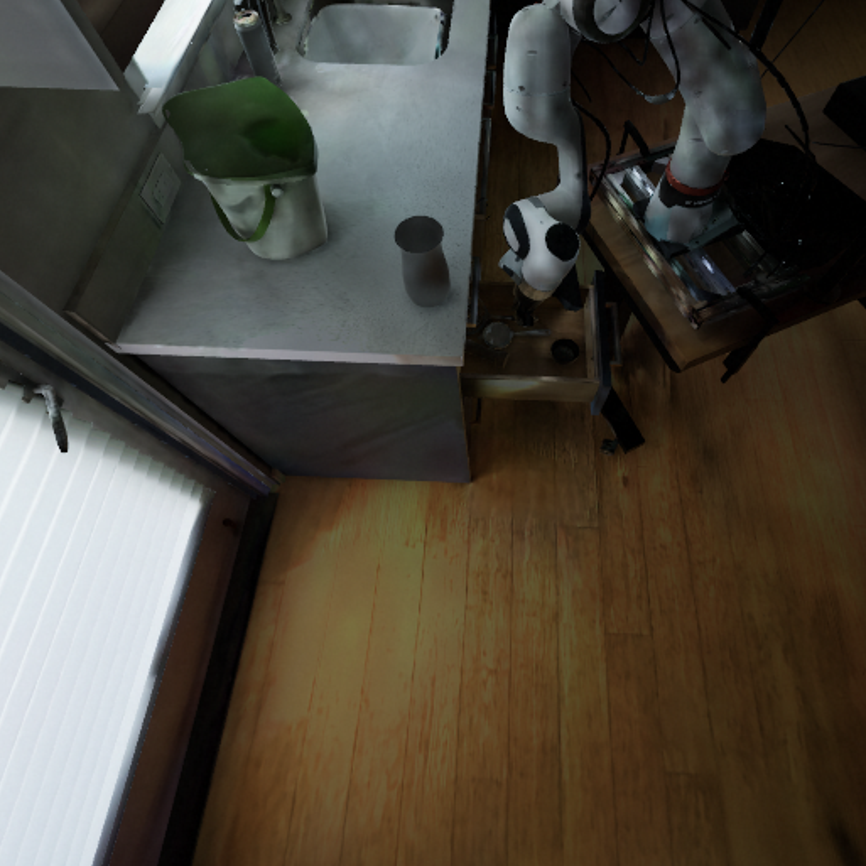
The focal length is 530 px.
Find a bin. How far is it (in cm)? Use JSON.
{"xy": [238, 147], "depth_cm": 86.6}
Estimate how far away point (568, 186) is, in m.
1.046
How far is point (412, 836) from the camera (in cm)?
133.5
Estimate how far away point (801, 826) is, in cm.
134.7
